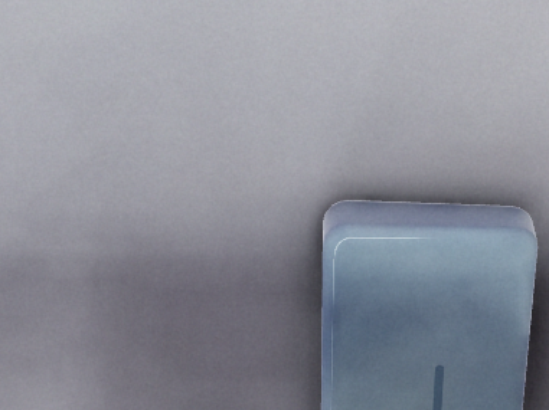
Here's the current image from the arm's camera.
How far from the camera would you say point (x=283, y=307) is? A rough figure will do.
Answer:
~7 inches
What's the distance between point (x=347, y=2) and point (x=209, y=99)? A rough figure will do.
Answer:
~1 inch
What's the distance from my viewpoint to point (x=121, y=186)? A rough figure will do.
Answer:
~7 inches
